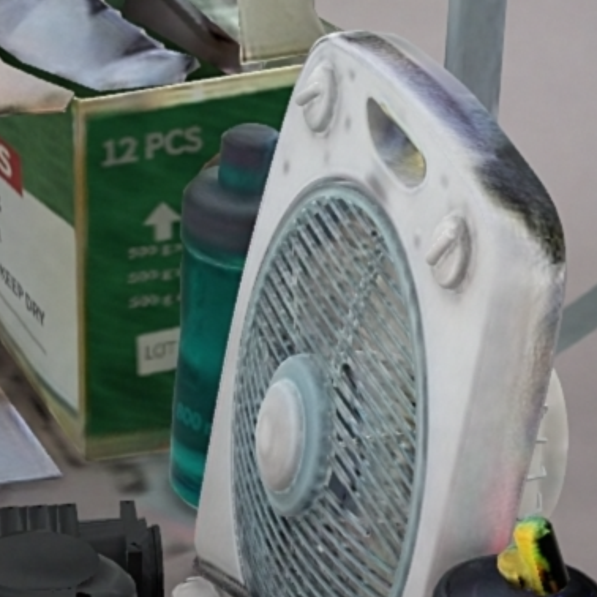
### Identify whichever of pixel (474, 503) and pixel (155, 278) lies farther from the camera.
The farther one is pixel (155, 278).

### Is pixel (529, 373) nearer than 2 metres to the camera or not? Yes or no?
Yes

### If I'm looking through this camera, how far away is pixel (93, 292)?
Depth: 2.10 metres.

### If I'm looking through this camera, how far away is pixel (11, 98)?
Around 2.04 metres.

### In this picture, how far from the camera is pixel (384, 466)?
Close to 1.75 metres.

